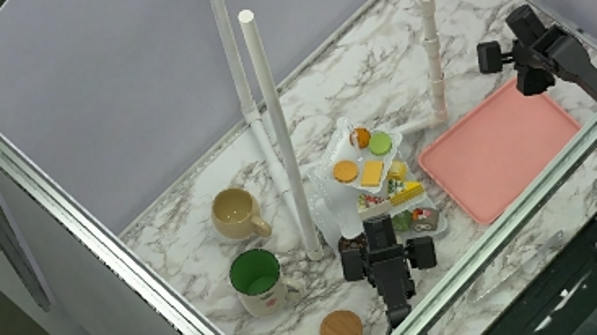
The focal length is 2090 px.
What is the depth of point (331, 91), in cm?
453.4
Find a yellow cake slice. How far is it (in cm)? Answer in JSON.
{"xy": [396, 189], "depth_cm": 419.4}
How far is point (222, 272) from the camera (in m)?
4.320
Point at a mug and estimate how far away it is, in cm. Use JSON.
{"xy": [259, 272], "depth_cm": 428.0}
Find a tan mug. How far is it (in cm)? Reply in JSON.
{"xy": [228, 218], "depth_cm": 438.0}
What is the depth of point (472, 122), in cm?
446.2
